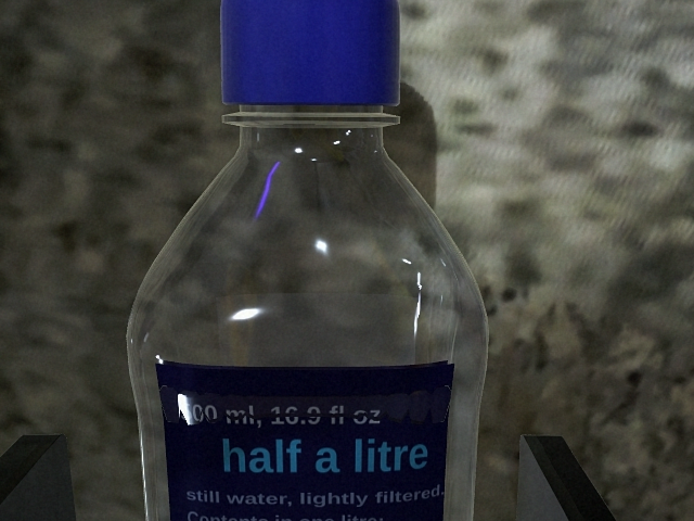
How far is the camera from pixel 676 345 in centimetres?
15.7

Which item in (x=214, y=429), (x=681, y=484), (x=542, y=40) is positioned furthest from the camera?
(x=681, y=484)

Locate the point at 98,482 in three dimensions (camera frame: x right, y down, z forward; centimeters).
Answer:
(-6.5, 5.8, 16.5)

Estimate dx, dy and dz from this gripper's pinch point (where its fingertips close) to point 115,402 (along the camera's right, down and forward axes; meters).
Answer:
(-0.049, -0.003, 0.029)

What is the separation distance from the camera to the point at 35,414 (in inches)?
6.33

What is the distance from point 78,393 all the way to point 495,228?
4.38 inches

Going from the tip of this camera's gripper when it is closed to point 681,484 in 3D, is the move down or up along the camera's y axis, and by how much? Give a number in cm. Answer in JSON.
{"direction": "down", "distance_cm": 2.0}

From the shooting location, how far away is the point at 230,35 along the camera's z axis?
0.332 feet

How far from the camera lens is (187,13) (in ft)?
0.456

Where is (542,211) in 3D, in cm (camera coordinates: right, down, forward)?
(4.6, -1.2, 14.9)

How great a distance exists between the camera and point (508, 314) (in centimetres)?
15.5

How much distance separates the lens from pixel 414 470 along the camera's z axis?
0.097 m

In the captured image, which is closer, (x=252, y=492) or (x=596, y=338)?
(x=252, y=492)

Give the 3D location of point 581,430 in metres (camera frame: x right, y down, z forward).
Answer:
(0.060, 0.044, 0.162)

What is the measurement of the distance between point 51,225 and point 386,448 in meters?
0.100

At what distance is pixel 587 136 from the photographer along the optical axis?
145 mm

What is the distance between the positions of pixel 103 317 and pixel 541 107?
4.54 inches

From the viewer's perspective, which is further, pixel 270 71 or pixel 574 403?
pixel 574 403

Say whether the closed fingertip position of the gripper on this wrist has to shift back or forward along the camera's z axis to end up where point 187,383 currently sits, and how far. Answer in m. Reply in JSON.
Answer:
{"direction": "back", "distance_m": 0.038}

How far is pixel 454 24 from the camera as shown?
0.458 feet

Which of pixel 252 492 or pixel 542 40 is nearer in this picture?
pixel 252 492

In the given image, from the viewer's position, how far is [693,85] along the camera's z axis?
14.3 cm

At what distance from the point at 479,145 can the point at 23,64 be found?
0.105 m

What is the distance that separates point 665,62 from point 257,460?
122mm

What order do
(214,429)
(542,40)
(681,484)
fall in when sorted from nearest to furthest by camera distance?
1. (214,429)
2. (542,40)
3. (681,484)

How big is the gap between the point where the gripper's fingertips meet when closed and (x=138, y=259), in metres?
0.060
